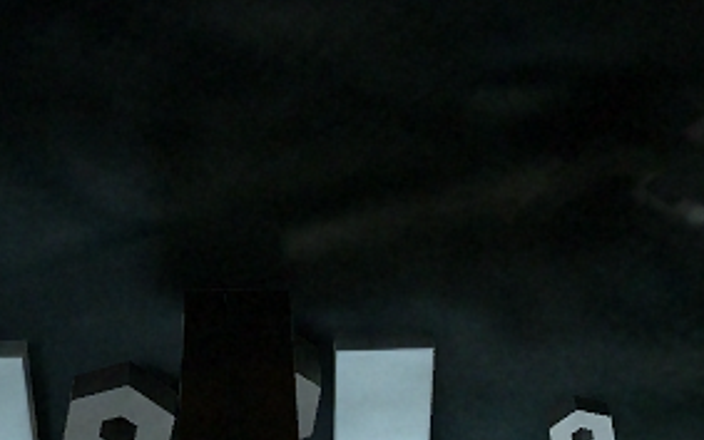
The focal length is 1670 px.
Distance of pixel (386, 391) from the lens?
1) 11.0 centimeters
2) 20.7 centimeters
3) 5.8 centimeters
2) 20.7 centimeters
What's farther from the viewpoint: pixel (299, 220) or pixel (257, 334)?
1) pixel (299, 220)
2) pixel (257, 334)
1) pixel (299, 220)
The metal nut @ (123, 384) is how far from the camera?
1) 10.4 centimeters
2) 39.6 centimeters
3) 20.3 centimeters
3) 20.3 centimeters
